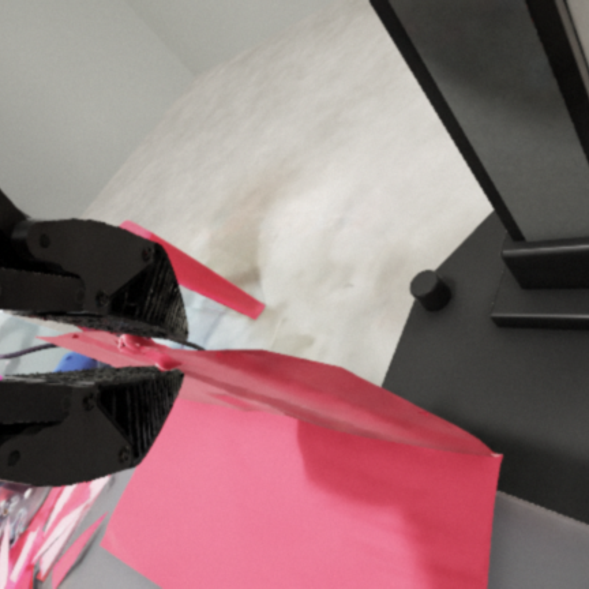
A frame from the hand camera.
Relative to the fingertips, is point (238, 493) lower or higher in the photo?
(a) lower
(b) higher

a

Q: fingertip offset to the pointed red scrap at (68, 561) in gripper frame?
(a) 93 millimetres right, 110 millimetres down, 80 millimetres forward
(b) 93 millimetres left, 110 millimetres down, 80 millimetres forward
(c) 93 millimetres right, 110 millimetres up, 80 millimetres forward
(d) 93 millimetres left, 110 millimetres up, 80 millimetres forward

b

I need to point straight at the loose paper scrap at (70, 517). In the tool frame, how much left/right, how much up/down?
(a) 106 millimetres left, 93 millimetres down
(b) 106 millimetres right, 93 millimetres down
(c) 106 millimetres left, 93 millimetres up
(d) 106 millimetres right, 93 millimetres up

a

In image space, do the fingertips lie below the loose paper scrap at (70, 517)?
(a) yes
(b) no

b

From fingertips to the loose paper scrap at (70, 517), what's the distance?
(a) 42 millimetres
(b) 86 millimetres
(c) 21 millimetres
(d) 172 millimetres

d

